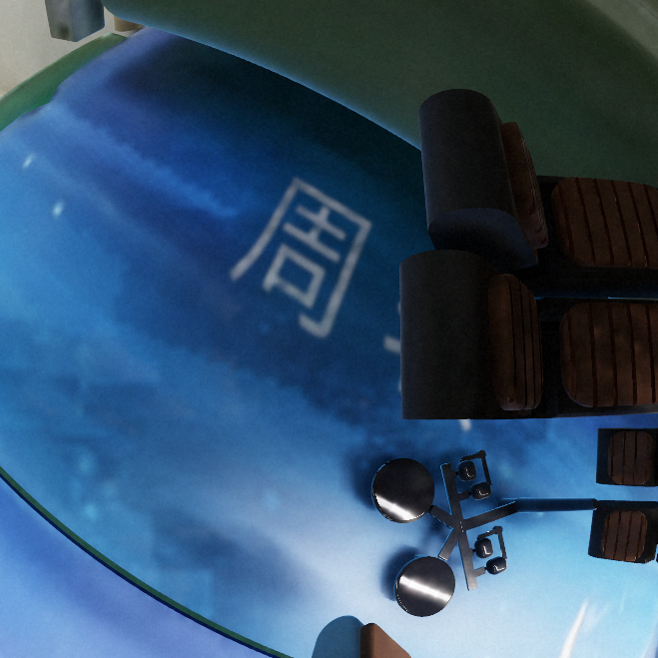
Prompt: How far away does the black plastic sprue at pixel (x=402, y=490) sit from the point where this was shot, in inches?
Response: around 4.7in

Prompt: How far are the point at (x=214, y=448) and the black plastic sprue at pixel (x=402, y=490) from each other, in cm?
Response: around 6.5cm

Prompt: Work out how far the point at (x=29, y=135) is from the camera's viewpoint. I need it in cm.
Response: around 16.0cm

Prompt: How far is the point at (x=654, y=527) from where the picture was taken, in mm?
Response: around 80mm

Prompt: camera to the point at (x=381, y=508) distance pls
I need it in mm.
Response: around 116mm

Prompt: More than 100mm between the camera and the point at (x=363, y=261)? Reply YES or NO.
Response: YES

